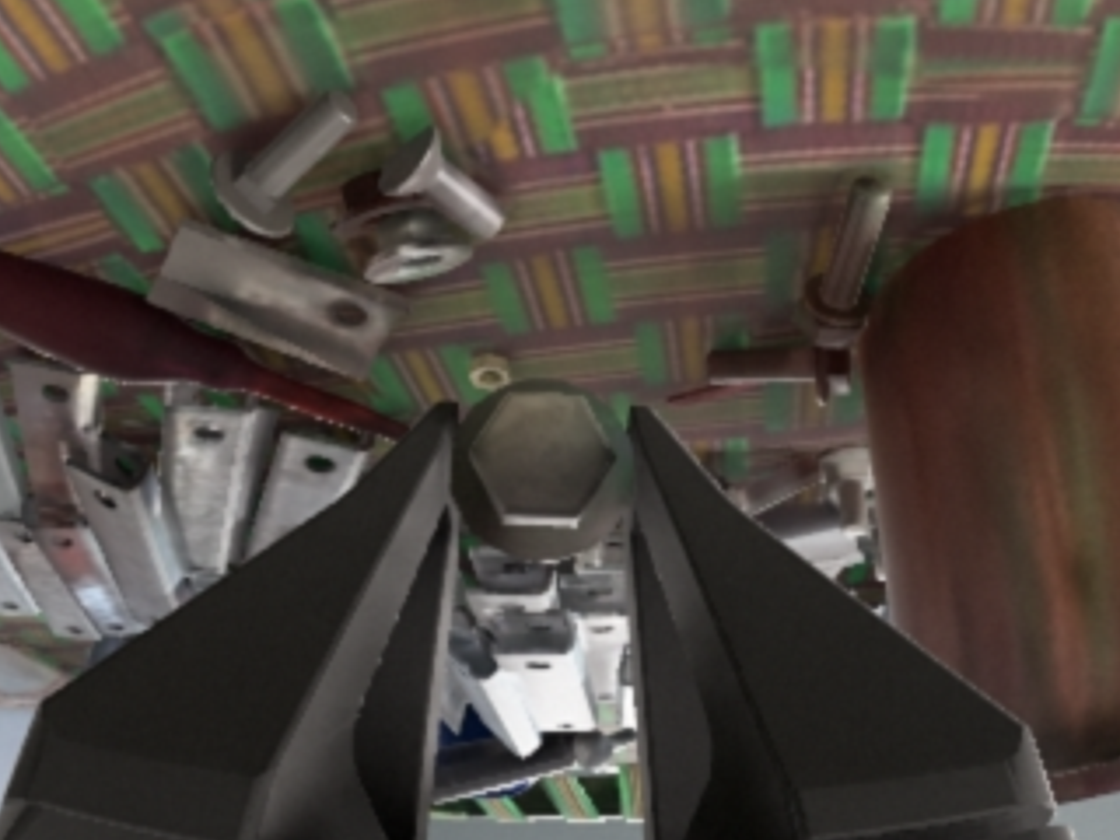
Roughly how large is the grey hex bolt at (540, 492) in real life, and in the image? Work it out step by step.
True span ~ 2.5 cm
Edges: (540, 378), (540, 562)
Span in pixels = 562 - 378 = 184 px
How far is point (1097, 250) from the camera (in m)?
0.166
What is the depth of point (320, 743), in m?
0.050
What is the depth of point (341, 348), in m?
0.230
